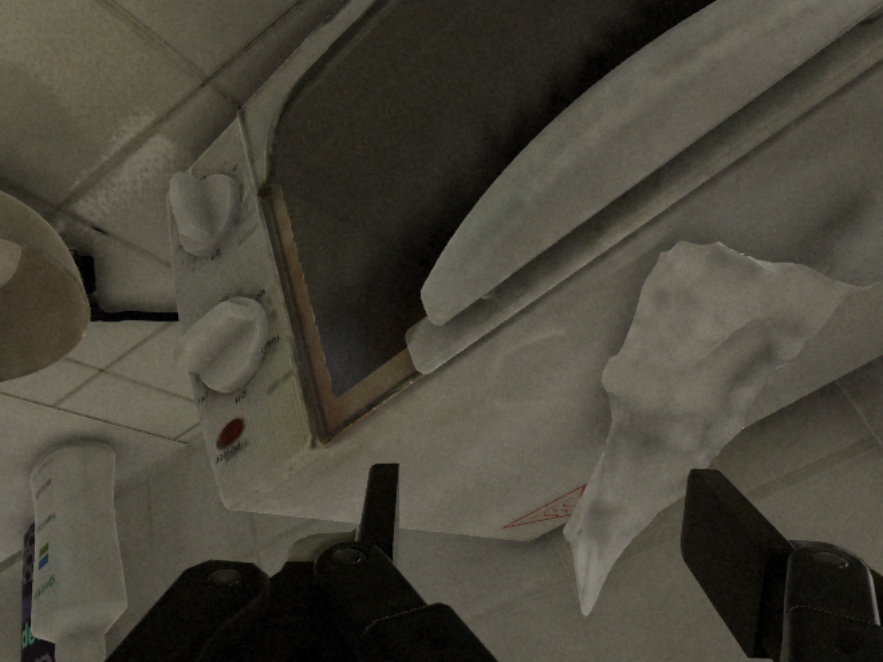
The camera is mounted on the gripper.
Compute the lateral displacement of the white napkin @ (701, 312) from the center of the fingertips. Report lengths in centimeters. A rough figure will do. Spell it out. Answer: Six centimetres to the right.
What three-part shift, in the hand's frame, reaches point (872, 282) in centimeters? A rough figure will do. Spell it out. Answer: Ten centimetres to the right, then four centimetres up, then four centimetres forward.
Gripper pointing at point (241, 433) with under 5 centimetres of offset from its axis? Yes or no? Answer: No.
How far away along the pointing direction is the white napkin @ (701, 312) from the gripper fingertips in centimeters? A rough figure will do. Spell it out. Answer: Six centimetres.
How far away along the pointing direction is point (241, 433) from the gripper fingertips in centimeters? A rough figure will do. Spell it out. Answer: Eleven centimetres.
